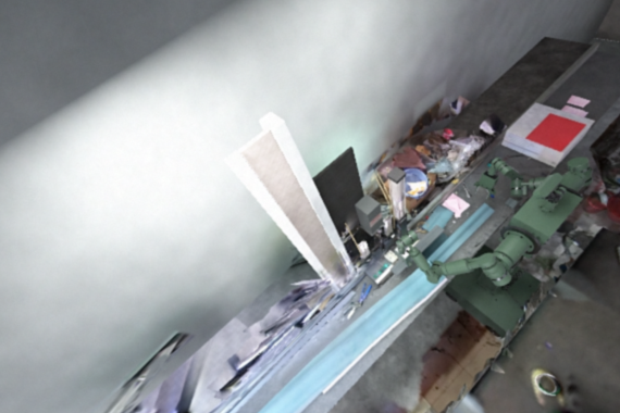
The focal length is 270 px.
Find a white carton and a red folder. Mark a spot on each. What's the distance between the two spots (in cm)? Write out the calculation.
White carton: at (516, 133), depth ≈ 214.8 cm
Red folder: at (553, 125), depth ≈ 208.5 cm
Offset in the image plane ≈ 24.6 cm
Depth offset = 214.8 - 208.5 = 6.3 cm
Straight-line distance = √(offset in the image plane² + depth offset²) = √(24.6² + 6.3²) = 25.4 cm
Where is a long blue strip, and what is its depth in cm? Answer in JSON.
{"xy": [473, 223], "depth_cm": 197.6}
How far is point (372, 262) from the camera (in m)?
1.947
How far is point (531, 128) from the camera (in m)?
2.133
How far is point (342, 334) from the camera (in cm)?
175.9
